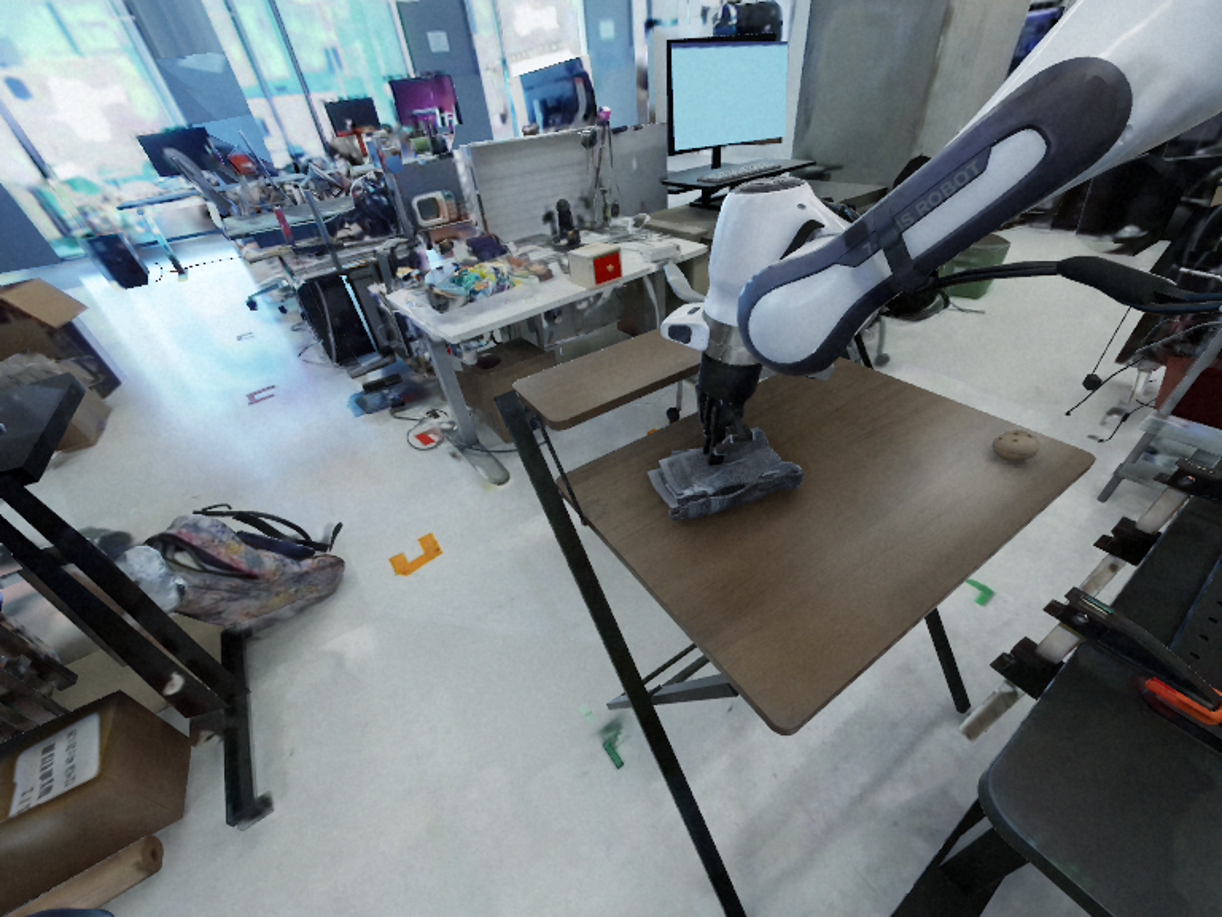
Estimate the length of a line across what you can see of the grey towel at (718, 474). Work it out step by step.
Actual span ≈ 18.1 cm
Edges: (657, 492), (779, 457)
Apparent span = √((779 - 657)² + (492 - 457)²) = 127 px
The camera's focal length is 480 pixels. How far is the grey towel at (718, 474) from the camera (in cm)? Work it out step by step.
Distance from the camera = focal length · actual span / apparent span = 480 · 18.1 / 127 = 68.4 cm
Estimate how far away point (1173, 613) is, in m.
0.415
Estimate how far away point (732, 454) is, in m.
0.709
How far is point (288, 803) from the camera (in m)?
1.051
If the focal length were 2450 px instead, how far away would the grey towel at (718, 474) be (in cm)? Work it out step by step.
Distance from the camera = focal length · actual span / apparent span = 2450 · 18.1 / 127 = 349.2 cm
